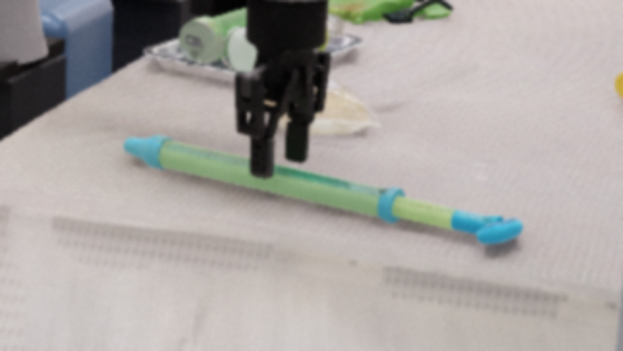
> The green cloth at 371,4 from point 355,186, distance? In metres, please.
Roughly 0.80 m in a straight line.
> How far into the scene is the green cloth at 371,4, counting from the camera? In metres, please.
The camera is 2.43 m from the green cloth at 371,4.
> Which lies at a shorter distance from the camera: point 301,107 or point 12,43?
point 301,107
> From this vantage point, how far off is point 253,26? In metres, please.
Around 1.65 m.
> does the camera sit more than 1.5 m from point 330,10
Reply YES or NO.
YES
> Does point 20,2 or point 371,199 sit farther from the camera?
That's point 20,2.
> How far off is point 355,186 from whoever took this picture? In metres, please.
The camera is 1.67 m from point 355,186.
